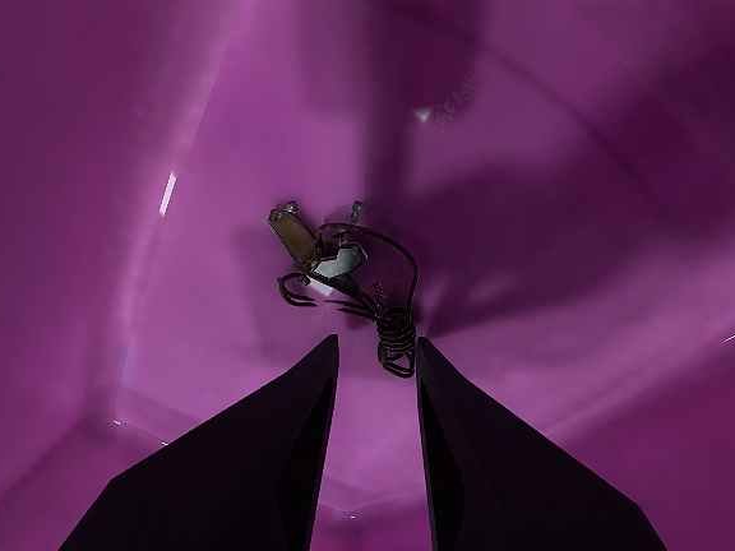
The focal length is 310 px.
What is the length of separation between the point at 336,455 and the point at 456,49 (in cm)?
19.9

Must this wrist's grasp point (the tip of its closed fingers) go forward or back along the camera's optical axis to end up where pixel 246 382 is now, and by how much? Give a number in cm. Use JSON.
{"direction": "forward", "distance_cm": 3.7}

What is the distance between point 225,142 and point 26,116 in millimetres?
41

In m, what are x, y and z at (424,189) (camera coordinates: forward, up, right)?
(0.092, 0.026, 0.017)

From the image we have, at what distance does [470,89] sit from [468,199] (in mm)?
29

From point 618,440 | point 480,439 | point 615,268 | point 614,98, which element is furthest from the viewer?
point 618,440

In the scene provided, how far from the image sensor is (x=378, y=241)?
0.337 ft

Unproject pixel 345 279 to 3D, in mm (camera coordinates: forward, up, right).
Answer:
(110, -2, -8)

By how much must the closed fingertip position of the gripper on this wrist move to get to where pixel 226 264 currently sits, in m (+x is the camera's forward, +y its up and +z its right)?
(0.001, 0.032, -0.057)

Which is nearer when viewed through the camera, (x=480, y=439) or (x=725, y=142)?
(x=480, y=439)

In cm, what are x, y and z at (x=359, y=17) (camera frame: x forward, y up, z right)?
(7.3, 6.1, -0.2)

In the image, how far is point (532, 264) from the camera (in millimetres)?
101

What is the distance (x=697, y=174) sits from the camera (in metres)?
0.081

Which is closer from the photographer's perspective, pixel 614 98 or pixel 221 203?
pixel 614 98

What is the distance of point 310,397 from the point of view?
77mm

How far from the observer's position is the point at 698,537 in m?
0.095

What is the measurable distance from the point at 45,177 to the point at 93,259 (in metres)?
0.043

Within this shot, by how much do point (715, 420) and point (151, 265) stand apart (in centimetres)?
21.2

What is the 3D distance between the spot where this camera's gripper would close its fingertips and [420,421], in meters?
0.029

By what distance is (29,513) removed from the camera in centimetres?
16.0

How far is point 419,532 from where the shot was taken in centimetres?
18.5

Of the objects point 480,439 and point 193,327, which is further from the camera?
point 193,327

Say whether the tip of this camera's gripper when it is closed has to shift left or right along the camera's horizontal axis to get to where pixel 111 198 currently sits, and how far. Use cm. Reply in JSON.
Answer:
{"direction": "left", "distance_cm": 8.2}

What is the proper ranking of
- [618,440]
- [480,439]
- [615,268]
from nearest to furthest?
[480,439] → [615,268] → [618,440]

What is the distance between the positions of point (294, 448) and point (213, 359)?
0.077 m

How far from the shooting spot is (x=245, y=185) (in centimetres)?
9.9

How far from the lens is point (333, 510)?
0.753 ft
